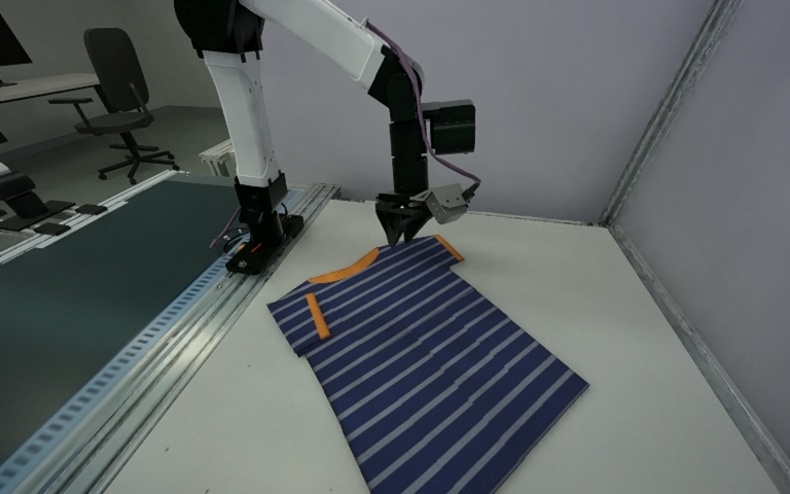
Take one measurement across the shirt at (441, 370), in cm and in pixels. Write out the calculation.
Actual span ≈ 41.3 cm
Endpoints: (374, 248), (504, 482)
Span in pixels = √((504 - 374)² + (482 - 248)²) = 268 px
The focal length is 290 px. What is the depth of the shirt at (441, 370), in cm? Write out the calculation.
Depth = focal length · actual span / span in pixels = 290 · 41.3 / 268 = 44.7 cm
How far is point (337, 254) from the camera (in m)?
0.605
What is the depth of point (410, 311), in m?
0.480
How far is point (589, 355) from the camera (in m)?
0.421
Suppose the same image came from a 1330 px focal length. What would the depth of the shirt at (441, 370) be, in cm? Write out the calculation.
Depth = focal length · actual span / span in pixels = 1330 · 41.3 / 268 = 205.0 cm
